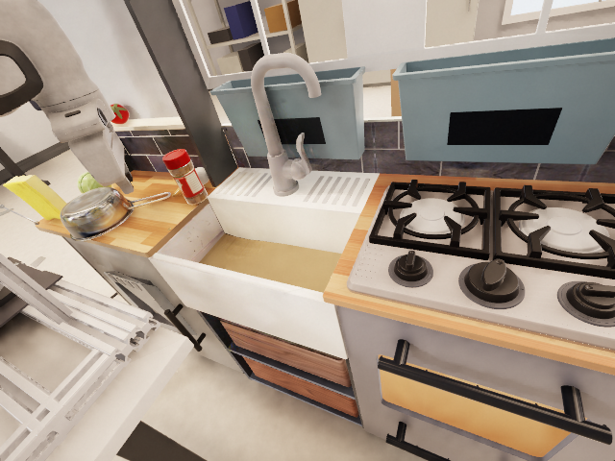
As for the knob located at (493, 275) and the spice jar located at (186, 178), the farther away is the spice jar.
To fit around the knob located at (493, 275), the fingers should spread 1.8 in.
